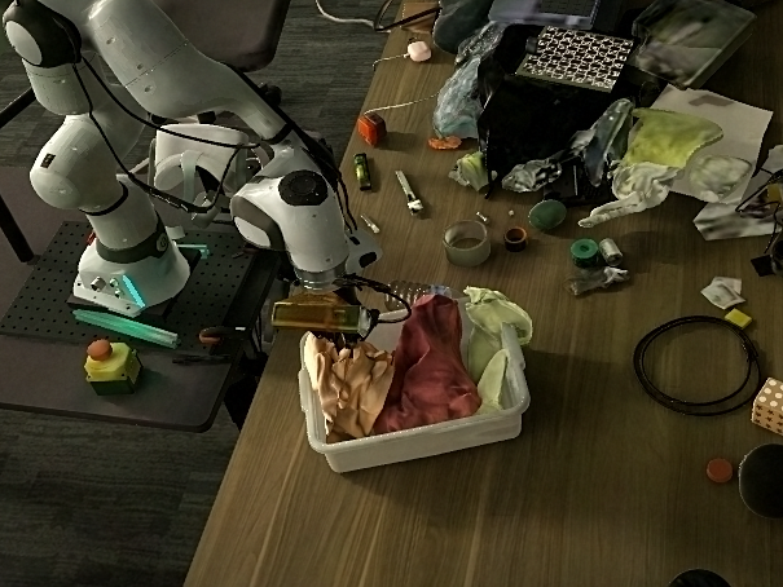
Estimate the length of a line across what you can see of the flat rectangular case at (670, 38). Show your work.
Physical size ≈ 21.2 cm
Edges: (633, 24), (725, 59)
Size in the image = √((725 − 633)² + (59 − 24)²) = 98 px
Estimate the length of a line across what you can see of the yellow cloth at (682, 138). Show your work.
Physical size ≈ 16.7 cm
Edges: (634, 137), (721, 139)
Size in the image = √((721 − 634)² + (139 − 137)²) = 87 px
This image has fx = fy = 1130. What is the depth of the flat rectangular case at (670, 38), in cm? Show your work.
Distance from the camera = focal length × physical size / size in the image = 1130 × 21.2 / 98 = 244.4 cm
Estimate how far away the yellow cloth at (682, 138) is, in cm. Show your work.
Distance from the camera = focal length × physical size / size in the image = 1130 × 16.7 / 87 = 216.9 cm
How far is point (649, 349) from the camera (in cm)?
194.8
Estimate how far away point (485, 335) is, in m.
1.95
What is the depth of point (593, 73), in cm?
228.6
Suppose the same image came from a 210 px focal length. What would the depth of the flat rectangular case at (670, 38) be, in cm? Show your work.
Distance from the camera = focal length × physical size / size in the image = 210 × 21.2 / 98 = 45.4 cm
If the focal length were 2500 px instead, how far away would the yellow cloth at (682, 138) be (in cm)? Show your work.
Distance from the camera = focal length × physical size / size in the image = 2500 × 16.7 / 87 = 479.9 cm
